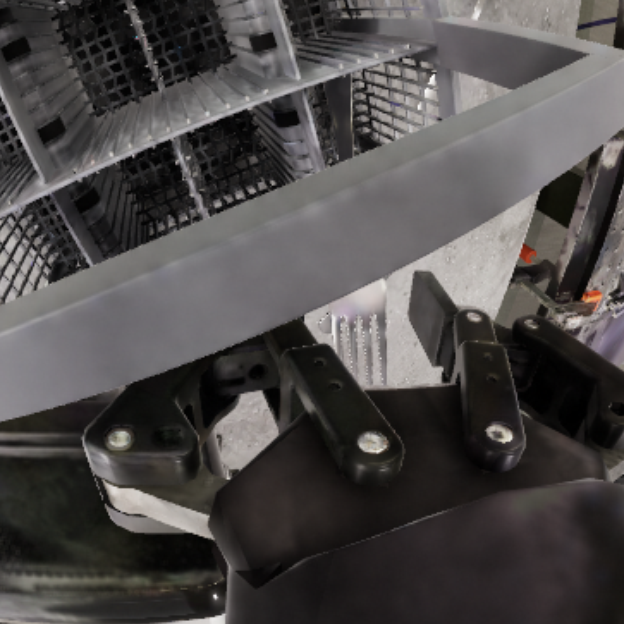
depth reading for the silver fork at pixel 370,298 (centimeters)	16.4
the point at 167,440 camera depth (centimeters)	8.5
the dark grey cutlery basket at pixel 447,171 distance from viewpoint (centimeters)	5.8
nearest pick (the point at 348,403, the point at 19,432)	point at 348,403
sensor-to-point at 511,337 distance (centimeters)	13.0
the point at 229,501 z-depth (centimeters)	7.3
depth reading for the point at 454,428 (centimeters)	9.1
